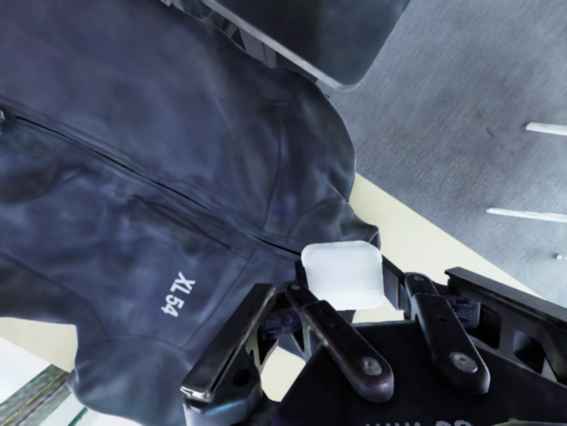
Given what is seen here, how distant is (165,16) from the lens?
20.1 cm

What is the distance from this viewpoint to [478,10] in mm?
842

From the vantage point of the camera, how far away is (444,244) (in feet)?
0.893

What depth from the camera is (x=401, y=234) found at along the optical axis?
271 mm

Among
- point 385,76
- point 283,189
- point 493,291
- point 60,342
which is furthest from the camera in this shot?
point 385,76

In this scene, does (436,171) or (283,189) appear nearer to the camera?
(283,189)

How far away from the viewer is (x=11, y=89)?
0.760ft

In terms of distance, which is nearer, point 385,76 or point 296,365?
point 296,365

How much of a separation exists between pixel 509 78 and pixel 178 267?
137.5 centimetres

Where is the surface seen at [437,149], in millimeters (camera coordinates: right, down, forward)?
(670, -275, 923)

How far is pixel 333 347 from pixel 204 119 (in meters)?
0.236

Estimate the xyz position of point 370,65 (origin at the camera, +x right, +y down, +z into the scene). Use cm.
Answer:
(8.3, -14.1, 20.3)

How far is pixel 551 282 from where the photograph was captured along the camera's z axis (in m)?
1.006

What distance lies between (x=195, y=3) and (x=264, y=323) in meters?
0.289

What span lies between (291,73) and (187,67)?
0.357 feet

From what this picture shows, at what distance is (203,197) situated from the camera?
0.248 meters

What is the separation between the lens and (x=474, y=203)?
95.5 cm

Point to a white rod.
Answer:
(551, 217)
